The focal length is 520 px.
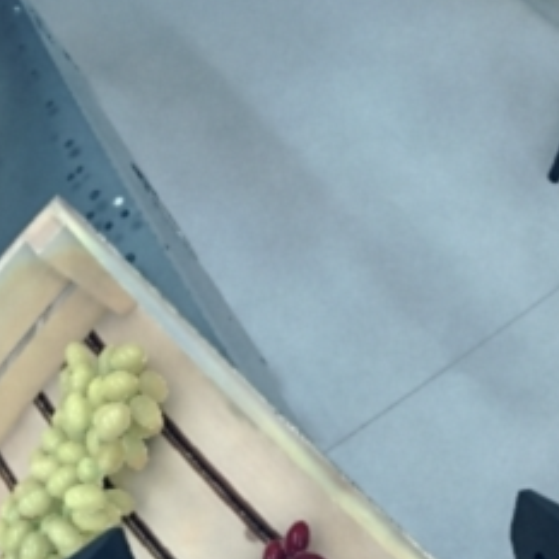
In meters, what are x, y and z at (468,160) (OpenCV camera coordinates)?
(0.367, -0.250, 0.985)

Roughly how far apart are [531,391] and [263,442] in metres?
0.596

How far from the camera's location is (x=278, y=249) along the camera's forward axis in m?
0.983

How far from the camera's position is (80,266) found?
356mm

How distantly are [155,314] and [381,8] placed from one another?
4.062 feet

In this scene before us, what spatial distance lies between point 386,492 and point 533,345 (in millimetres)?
354

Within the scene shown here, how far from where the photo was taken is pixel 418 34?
3.815ft

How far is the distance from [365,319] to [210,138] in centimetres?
54.6

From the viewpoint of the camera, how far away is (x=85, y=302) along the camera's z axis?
1.355ft

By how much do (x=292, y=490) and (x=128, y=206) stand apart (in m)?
0.310

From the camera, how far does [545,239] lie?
0.884 meters

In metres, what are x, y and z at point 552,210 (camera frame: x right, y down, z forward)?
(0.513, -0.152, 0.905)

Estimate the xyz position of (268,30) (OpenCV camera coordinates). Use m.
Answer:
(-0.039, -0.652, 1.265)

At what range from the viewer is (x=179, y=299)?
0.442 metres

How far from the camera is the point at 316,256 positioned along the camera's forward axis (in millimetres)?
959

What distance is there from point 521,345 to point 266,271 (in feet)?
1.556

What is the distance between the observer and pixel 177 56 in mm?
1294

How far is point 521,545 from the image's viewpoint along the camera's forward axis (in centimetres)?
9.3
